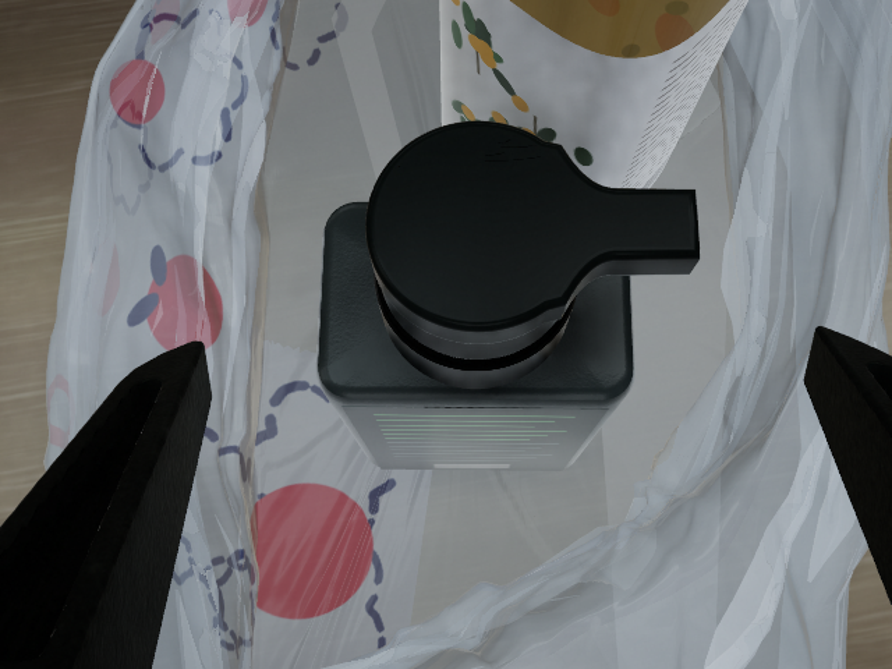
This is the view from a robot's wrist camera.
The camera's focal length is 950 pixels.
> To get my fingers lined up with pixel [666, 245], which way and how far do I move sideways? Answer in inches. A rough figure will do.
1 right
